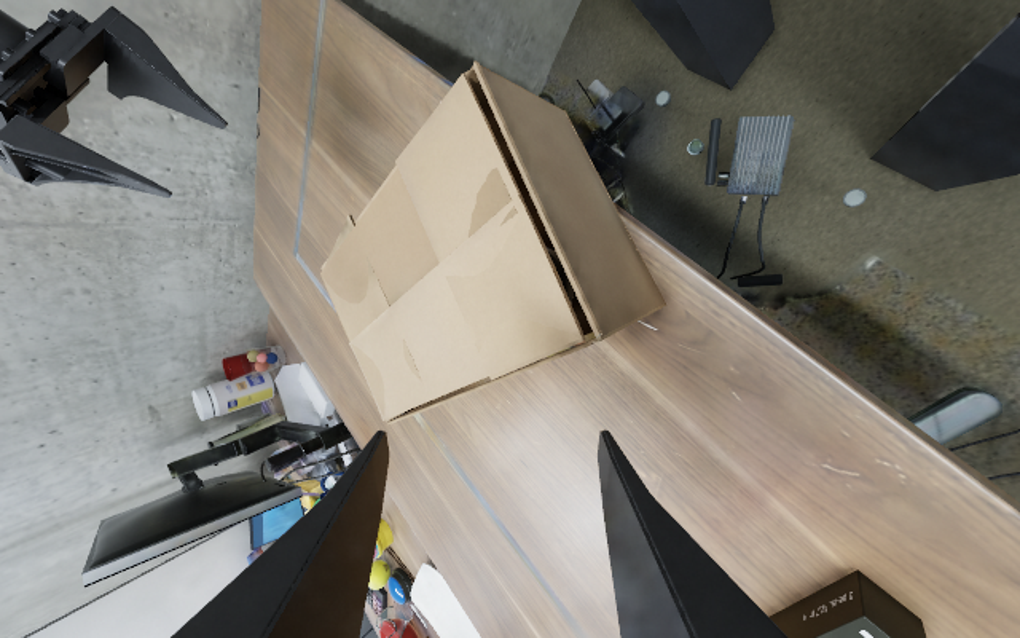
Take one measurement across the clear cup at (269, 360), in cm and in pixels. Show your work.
Actual size ≈ 13.3 cm
Endpoints: (242, 365), (284, 358)
Size in pixels = √((284 − 242)² + (365 − 358)²) = 43 px
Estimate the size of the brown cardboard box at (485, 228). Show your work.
Actual size ≈ 32.5 cm
Endpoints: (334, 307), (596, 170)
Size in pixels = √((596 − 334)² + (307 − 170)²) = 296 px
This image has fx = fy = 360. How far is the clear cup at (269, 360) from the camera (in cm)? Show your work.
Depth = focal length × actual size / size in pixels = 360 × 13.3 / 43 = 111.3 cm
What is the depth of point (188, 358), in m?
1.087
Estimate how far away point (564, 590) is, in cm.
49.4
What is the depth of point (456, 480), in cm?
60.2
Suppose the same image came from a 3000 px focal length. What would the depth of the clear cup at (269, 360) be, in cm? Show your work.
Depth = focal length × actual size / size in pixels = 3000 × 13.3 / 43 = 927.9 cm
